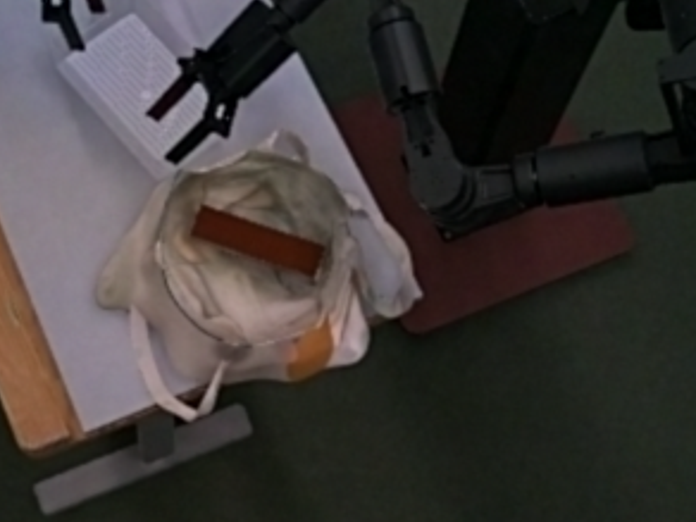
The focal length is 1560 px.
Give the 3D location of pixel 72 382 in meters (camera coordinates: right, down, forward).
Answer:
(-0.370, 0.164, 2.085)

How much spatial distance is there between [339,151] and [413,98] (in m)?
0.38

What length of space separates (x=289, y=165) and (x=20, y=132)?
15.67 inches

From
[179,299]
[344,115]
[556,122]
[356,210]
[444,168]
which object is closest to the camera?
[444,168]

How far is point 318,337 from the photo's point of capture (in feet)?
6.80

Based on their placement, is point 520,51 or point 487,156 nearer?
point 520,51

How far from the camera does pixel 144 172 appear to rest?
221.1 cm

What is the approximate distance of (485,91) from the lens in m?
2.47

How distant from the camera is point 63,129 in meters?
2.22

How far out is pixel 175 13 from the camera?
7.590 ft

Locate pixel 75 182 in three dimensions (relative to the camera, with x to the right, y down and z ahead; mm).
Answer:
(-387, -111, 2195)

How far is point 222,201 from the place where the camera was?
2.18 meters

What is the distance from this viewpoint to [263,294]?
2145 millimetres

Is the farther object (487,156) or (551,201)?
(487,156)

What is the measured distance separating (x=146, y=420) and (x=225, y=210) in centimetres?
43.1

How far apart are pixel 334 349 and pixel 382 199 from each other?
84.4 cm

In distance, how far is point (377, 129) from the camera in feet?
9.71
